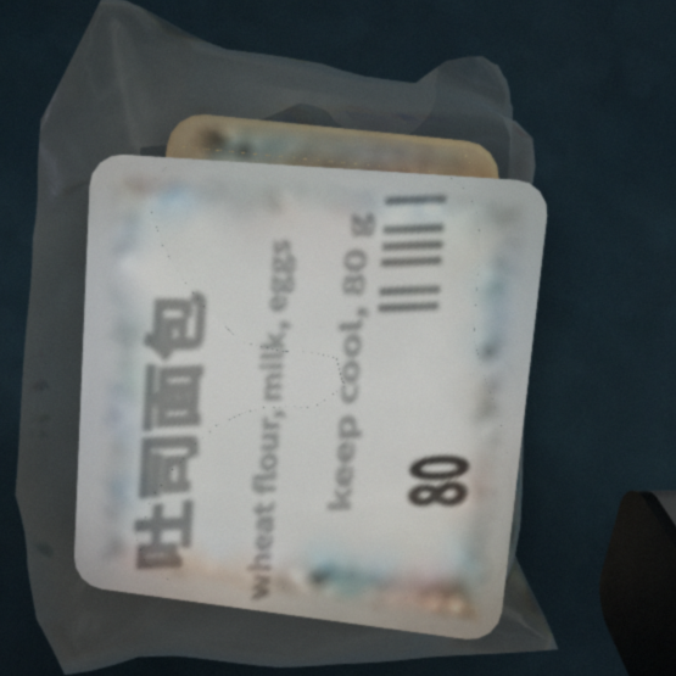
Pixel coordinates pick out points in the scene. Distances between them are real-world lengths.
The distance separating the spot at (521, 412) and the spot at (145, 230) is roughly 6 centimeters.
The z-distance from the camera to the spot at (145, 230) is 10 centimeters.
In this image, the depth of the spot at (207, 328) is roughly 10 centimeters.
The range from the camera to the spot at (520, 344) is 10 centimeters.
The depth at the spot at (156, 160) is 10 centimeters.
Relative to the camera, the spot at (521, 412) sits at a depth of 10 centimeters.
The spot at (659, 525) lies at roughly 7 centimeters from the camera.
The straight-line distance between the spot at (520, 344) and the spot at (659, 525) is 4 centimeters.
